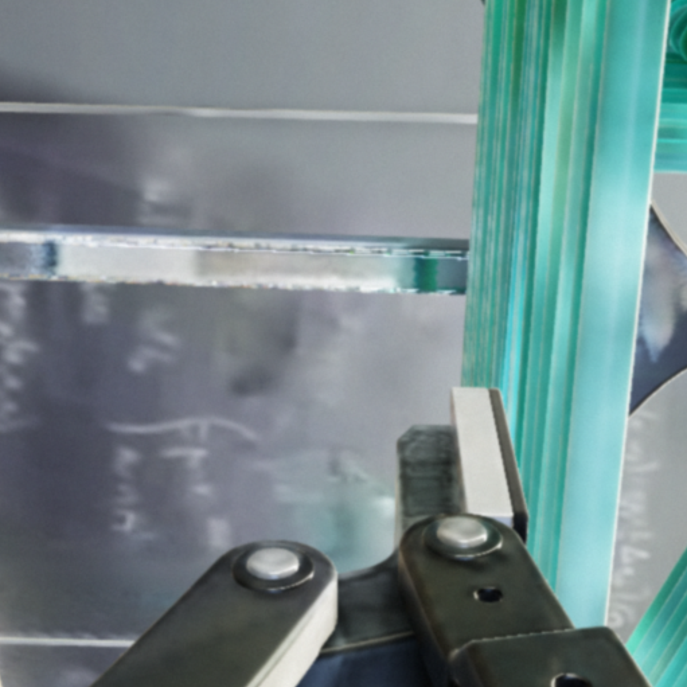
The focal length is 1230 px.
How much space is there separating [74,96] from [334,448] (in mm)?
675

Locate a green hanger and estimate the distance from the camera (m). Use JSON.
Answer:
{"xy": [600, 483], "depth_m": 0.205}

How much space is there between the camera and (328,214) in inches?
64.28

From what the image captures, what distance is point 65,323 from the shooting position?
1.764 meters

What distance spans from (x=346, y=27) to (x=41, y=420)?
0.795m

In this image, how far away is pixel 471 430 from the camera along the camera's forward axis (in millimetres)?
148

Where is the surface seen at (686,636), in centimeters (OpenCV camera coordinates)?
(12.8, 11.0, 46.5)

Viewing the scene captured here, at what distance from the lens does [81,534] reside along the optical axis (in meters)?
2.036

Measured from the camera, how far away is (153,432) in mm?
1889

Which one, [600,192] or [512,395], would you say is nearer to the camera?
[600,192]

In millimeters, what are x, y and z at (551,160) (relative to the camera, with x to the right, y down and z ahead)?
(40, -35, 235)

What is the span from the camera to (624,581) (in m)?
2.063

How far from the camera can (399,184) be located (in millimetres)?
1600

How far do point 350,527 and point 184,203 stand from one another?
0.650 metres

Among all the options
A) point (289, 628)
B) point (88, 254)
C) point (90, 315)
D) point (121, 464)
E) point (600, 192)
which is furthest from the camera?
point (121, 464)

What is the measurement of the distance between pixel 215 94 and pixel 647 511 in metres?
0.966

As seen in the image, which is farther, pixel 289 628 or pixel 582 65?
pixel 582 65

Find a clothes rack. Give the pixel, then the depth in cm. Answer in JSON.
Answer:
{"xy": [354, 273], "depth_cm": 63.7}

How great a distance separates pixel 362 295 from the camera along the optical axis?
5.623 ft
